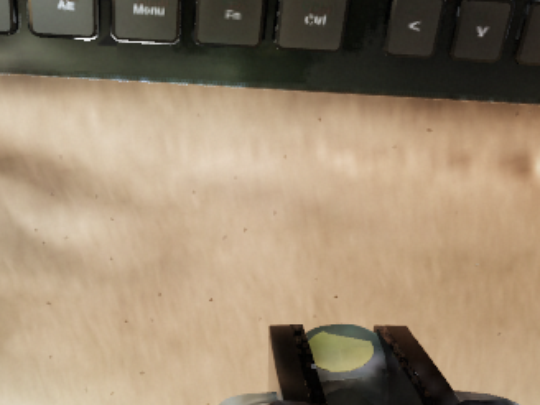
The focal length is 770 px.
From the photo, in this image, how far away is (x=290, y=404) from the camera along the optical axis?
125mm

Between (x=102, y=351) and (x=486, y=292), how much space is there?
0.141m

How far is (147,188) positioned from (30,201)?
1.64 inches

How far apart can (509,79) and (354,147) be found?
49mm

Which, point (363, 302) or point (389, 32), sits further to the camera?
point (363, 302)

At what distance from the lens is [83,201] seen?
0.262 metres

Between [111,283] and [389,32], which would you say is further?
[111,283]

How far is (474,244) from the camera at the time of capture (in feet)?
0.883

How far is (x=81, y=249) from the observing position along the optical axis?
0.887 ft

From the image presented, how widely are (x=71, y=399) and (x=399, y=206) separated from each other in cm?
14.4

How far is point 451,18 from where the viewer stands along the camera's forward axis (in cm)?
23.2

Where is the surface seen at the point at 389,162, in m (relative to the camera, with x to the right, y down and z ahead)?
(0.038, -0.013, 0.259)

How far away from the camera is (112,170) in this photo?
9.77 inches

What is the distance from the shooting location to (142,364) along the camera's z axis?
0.952ft

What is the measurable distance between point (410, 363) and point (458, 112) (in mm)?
126

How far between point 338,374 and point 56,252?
0.485 feet

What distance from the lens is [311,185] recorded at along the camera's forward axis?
0.840ft

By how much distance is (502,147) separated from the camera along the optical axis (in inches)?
10.26

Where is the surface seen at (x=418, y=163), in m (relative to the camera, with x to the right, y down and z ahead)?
(0.048, -0.012, 0.260)

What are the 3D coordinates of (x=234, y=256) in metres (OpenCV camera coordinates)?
(-0.012, 0.019, 0.269)
